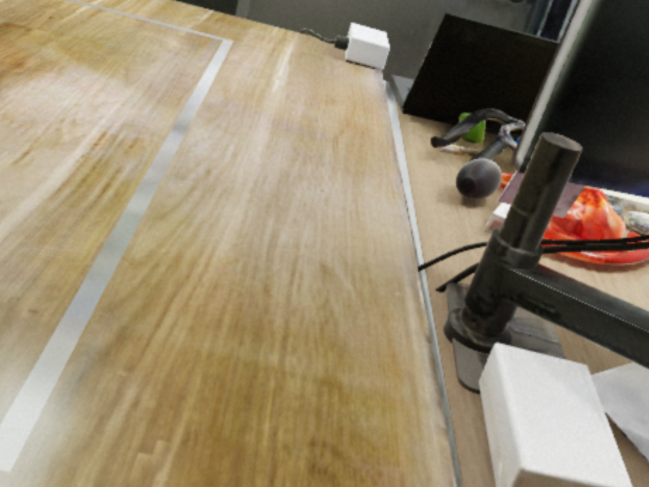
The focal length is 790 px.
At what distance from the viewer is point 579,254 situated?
0.936 meters

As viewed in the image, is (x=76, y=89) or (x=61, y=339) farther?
(x=76, y=89)

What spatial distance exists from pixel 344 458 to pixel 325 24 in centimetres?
236.7

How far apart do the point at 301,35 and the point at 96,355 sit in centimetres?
113.2

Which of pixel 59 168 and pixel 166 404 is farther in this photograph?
pixel 59 168

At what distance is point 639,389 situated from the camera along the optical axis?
0.712 m

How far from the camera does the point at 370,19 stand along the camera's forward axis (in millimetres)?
2662

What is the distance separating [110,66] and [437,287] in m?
0.548

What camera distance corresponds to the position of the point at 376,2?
2637 mm

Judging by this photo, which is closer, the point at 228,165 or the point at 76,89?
the point at 228,165

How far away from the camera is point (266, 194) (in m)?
0.796

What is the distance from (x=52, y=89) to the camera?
91.7cm

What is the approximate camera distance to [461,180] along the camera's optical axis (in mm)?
1021

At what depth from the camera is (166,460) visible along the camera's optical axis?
1.431 feet

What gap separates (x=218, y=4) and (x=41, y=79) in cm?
179.4

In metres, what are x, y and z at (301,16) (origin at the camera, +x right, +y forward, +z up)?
(-0.076, 2.661, 0.771)

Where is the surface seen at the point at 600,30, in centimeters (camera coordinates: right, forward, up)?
(23.9, 67.4, 18.4)
